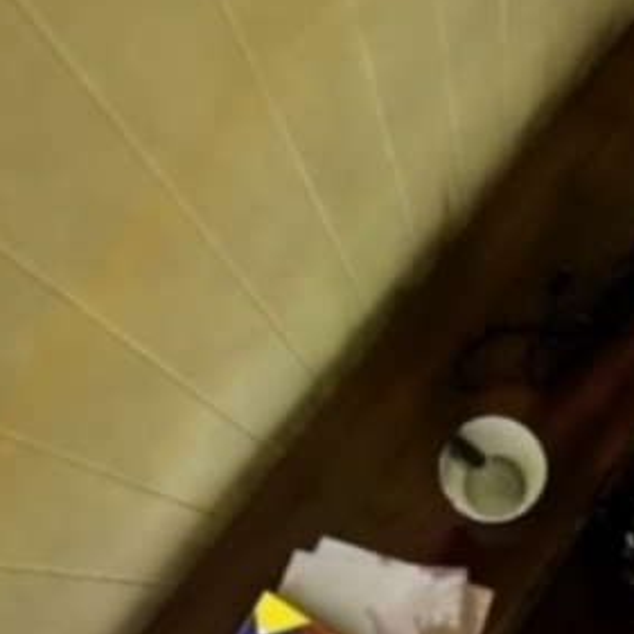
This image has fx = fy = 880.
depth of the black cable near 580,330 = 87.5 cm
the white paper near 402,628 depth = 82.9 cm
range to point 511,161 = 101.5 cm
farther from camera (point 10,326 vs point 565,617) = Point 565,617
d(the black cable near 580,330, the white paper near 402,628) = 33.3 cm
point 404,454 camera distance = 88.2 cm
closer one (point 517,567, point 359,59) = Point 359,59
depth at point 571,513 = 83.0 cm
